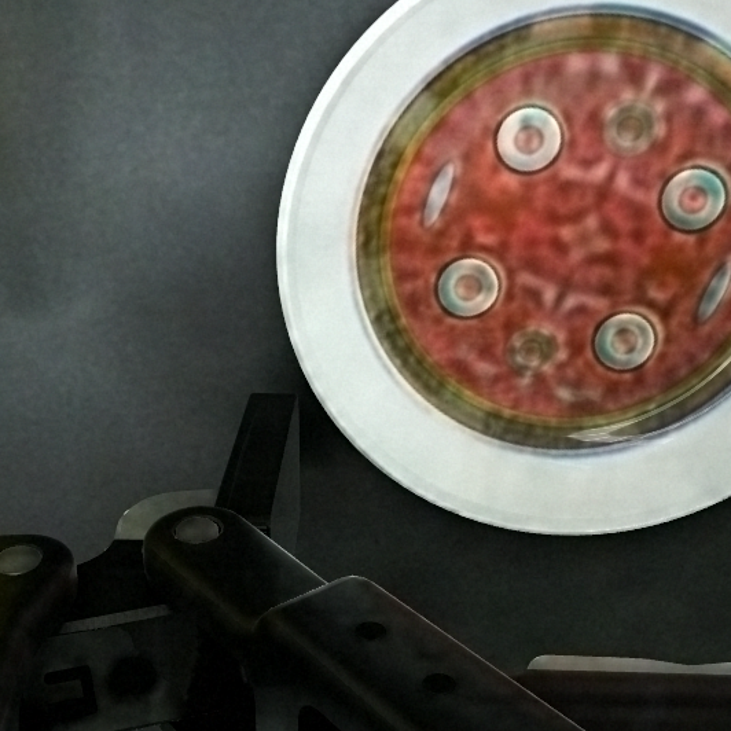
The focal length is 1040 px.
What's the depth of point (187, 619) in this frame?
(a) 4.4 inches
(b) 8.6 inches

(a) 4.4 inches

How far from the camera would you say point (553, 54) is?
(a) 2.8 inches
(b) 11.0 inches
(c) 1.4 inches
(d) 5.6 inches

(d) 5.6 inches

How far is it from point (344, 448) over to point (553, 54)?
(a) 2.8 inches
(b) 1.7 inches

(a) 2.8 inches

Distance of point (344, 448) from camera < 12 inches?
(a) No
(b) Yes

(b) Yes

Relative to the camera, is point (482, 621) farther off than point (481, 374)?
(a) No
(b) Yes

(b) Yes

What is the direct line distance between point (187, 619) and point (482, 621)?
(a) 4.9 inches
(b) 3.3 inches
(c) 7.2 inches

(b) 3.3 inches

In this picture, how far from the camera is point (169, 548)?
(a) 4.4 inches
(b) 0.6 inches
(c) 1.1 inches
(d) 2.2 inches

(a) 4.4 inches

